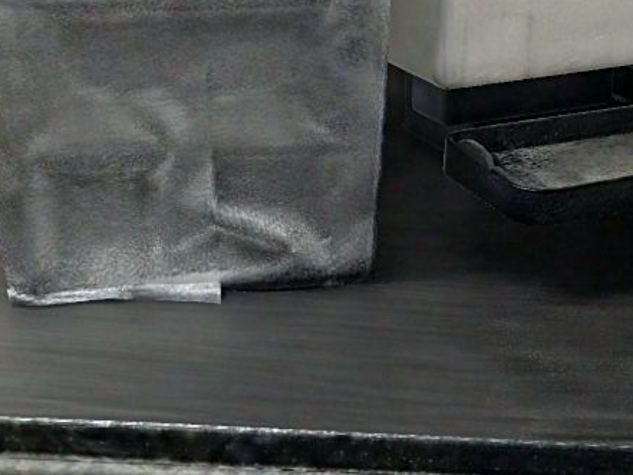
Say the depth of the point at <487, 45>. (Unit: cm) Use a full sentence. The camera sees the point at <487, 45> at a depth of 35.4 centimetres.
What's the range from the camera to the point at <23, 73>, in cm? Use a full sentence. The point at <23, 73> is at a depth of 31.9 centimetres.
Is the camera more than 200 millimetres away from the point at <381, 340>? yes
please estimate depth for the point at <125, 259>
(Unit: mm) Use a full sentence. The range from the camera to the point at <125, 259> is 347 millimetres.
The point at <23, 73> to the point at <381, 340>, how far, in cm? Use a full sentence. The point at <23, 73> and the point at <381, 340> sit about 9.7 centimetres from each other.
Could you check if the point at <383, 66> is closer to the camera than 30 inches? yes
